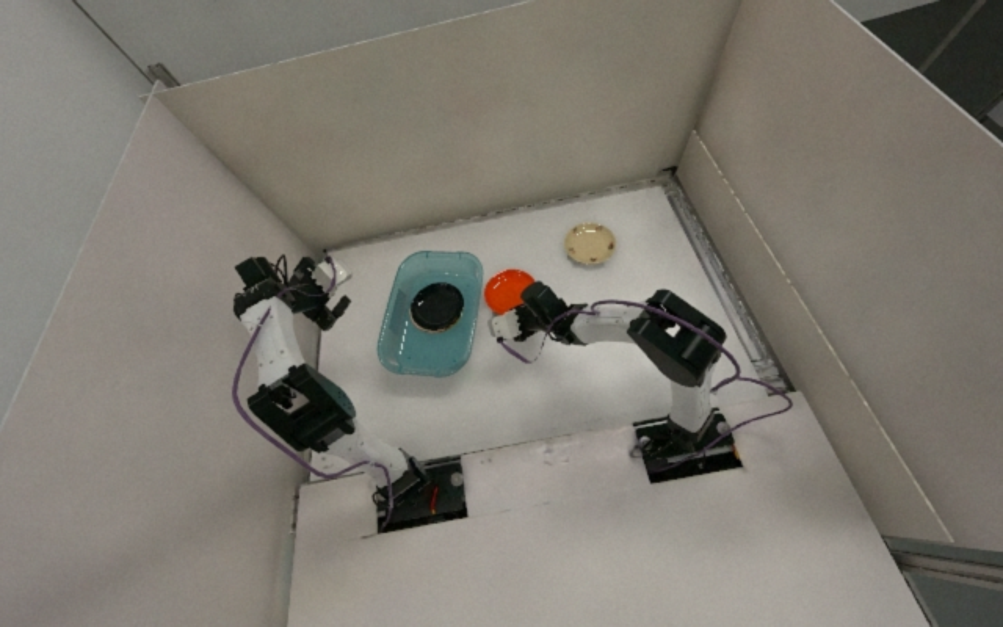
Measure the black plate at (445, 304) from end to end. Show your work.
Real span: about 15.0 cm
Endpoints: (410, 306), (463, 306)
Span in the image = 463 - 410 = 53 px
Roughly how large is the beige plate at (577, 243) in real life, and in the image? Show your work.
Real span: about 15.0 cm
Endpoints: (564, 243), (615, 243)
Span in the image = 615 - 564 = 51 px
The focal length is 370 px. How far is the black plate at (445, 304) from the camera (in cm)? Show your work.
Distance = focal length * real span / span in the image = 370 * 15.0 / 53 = 104.7 cm
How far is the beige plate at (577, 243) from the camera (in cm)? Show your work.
Distance = focal length * real span / span in the image = 370 * 15.0 / 51 = 108.8 cm
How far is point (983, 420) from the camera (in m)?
0.528
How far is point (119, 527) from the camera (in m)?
0.537
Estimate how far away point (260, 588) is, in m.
0.761
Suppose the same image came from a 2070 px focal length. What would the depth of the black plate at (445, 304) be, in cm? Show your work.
Distance = focal length * real span / span in the image = 2070 * 15.0 / 53 = 585.8 cm
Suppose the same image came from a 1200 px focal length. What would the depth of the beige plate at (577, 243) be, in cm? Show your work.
Distance = focal length * real span / span in the image = 1200 * 15.0 / 51 = 352.9 cm
